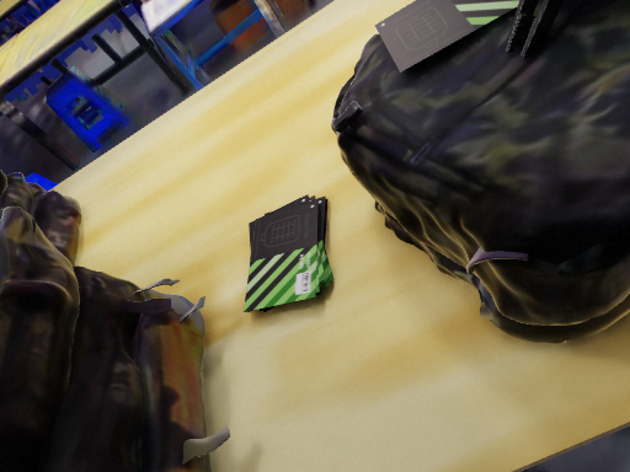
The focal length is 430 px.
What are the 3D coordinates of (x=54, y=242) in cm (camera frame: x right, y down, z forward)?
(-63.9, 1.7, 106.6)

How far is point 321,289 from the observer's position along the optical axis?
701 mm

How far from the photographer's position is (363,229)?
740 millimetres

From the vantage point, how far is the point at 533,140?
0.40 m

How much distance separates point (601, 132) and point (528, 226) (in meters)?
0.10

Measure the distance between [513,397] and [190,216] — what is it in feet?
2.44

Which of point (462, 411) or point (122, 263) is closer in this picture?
point (462, 411)

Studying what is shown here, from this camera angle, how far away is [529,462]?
464 mm

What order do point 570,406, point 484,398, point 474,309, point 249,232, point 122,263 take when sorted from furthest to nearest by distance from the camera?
point 122,263 > point 249,232 > point 474,309 > point 484,398 > point 570,406

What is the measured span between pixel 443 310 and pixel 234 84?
93.2 centimetres

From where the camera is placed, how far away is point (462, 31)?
53.9 cm

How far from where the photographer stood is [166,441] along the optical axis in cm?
55.8

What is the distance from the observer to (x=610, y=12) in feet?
1.45

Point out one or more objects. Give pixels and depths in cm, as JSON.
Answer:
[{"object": "black green striped card", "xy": [293, 271], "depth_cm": 72.8}, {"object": "camo backpack", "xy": [176, 349], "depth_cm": 65.4}]

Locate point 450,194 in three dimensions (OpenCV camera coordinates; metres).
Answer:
(0.140, -0.043, 0.448)

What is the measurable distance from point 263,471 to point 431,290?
1.115 feet

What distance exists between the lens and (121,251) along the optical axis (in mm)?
1038

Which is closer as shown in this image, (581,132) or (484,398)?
(581,132)
